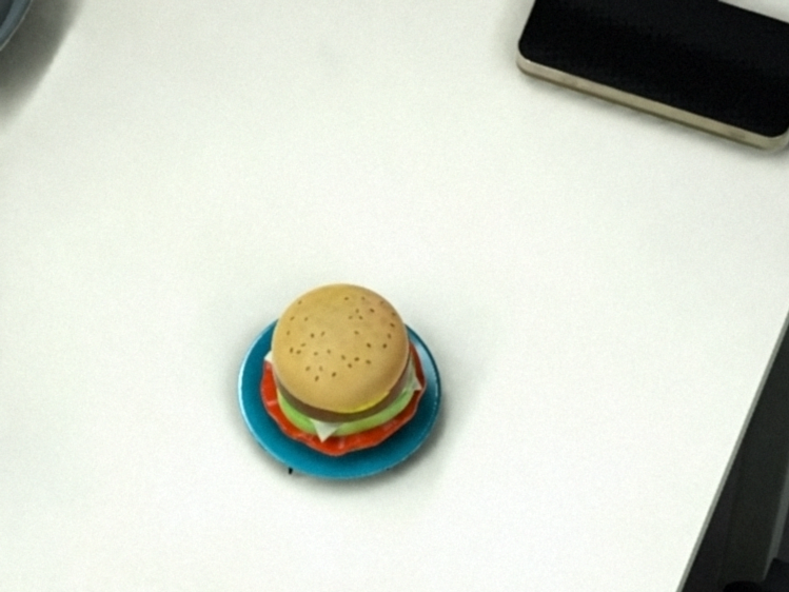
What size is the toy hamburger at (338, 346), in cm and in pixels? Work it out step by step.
True size ≈ 6.6 cm
Endpoints: (271, 346), (408, 346)
Apparent size = 408 - 271 = 137 px
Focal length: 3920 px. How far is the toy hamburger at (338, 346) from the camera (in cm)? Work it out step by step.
Distance from the camera = focal length * true size / apparent size = 3920 * 6.6 / 137 = 188.8 cm
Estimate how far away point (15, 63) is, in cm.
201.4
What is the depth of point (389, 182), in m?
1.993
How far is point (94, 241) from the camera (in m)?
1.971
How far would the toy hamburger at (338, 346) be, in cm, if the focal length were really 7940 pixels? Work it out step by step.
Distance from the camera = focal length * true size / apparent size = 7940 * 6.6 / 137 = 382.5 cm
